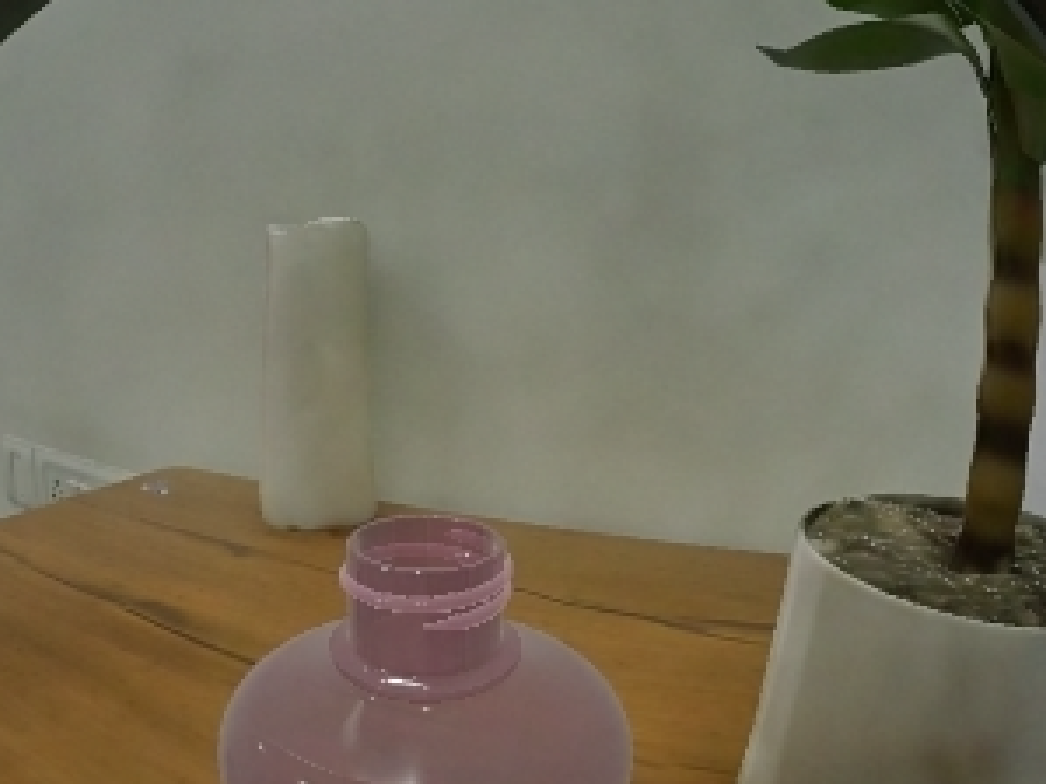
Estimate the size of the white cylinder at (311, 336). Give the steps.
Physical size: about 20.4 cm
Endpoints: (307, 224), (319, 531)
Size in pixels = sqrt((319 - 307)^2 + (531 - 224)^2) = 307 px
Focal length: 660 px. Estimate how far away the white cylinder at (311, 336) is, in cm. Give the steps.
Distance = focal length * physical size / size in pixels = 660 * 20.4 / 307 = 43.9 cm
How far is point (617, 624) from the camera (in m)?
0.317
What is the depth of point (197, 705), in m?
0.238
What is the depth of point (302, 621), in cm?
31.6
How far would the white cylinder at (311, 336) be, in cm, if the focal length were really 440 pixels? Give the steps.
Distance = focal length * physical size / size in pixels = 440 * 20.4 / 307 = 29.2 cm
